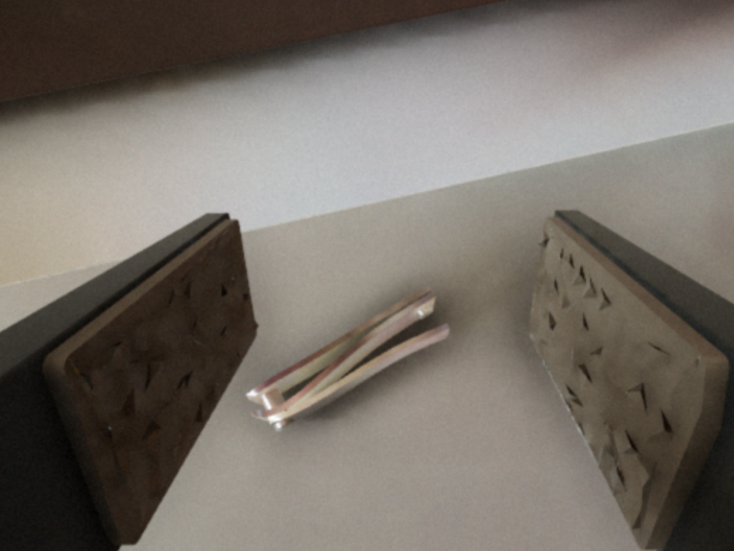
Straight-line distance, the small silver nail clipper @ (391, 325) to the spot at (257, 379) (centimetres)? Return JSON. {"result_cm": 3.4}
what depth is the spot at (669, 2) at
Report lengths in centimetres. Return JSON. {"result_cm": 77.5}
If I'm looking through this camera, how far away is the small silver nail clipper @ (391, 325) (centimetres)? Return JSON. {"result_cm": 9.3}
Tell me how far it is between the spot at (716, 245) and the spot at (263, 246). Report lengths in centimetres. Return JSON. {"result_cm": 11.5}
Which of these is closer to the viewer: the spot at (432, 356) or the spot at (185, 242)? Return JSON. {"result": "spot at (185, 242)"}
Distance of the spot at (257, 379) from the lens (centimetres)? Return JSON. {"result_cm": 10.0}
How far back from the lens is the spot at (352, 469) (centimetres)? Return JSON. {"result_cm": 9.1}
